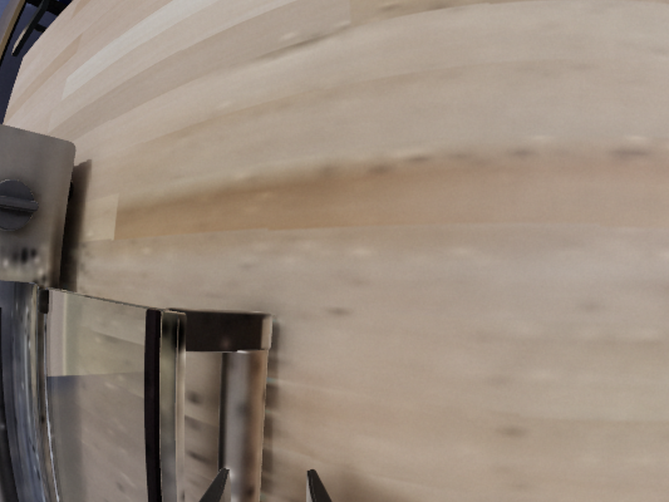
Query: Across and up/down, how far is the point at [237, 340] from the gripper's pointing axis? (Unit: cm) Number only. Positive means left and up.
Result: (1.3, 4.6)
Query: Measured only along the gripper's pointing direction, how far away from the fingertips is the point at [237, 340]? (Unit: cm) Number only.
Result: 3.1
